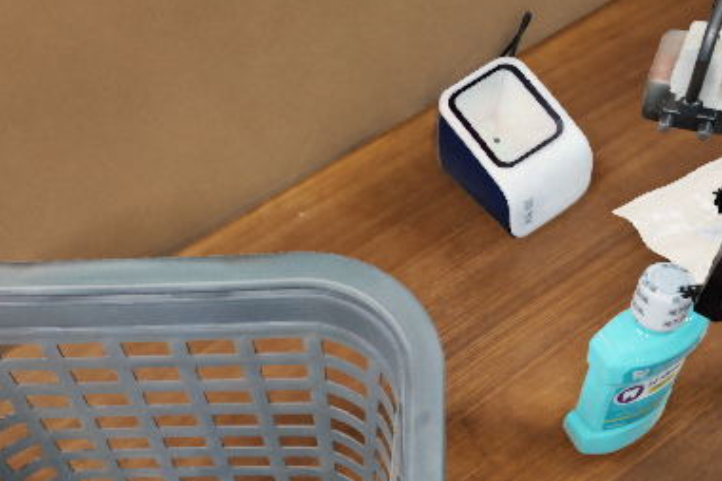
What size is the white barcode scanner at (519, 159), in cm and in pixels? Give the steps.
Real size ≈ 13.8 cm
Endpoints: (456, 83), (562, 210)
Size in the image = √((562 − 456)² + (210 − 83)²) = 165 px
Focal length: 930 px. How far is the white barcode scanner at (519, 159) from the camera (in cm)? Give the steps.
Distance from the camera = focal length × real size / size in the image = 930 × 13.8 / 165 = 77.8 cm
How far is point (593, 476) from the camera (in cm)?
66.4
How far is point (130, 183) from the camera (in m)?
0.742
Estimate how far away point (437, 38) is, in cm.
82.7
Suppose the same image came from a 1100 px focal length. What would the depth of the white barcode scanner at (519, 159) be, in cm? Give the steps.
Distance from the camera = focal length × real size / size in the image = 1100 × 13.8 / 165 = 92.0 cm
